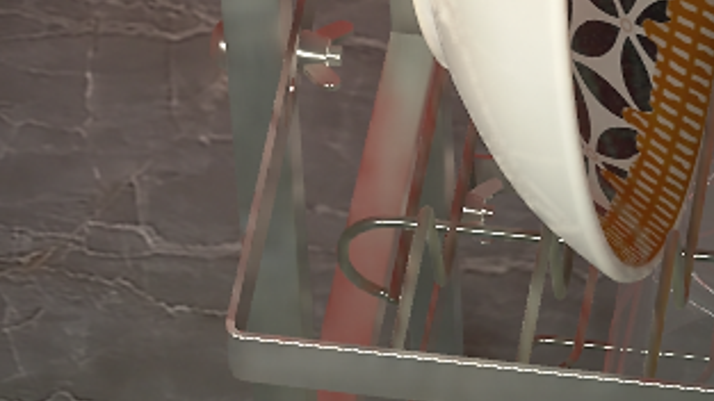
(1) How far off is point (261, 23) from whoever took this picture?
Options: 1.04 m | 2.14 m
Solution: 1.04 m
(2) Work out how far point (17, 324) is from the camera's viewpoint.
Options: 1.42 m | 0.71 m
Solution: 1.42 m
(3) Quick one: depth of point (304, 128)?
Options: 0.19 m | 0.38 m | 1.46 m | 0.74 m
Solution: 1.46 m
(4) Need the farther of point (354, 326) and point (468, 290) from the camera.
Options: point (468, 290) | point (354, 326)
Solution: point (468, 290)
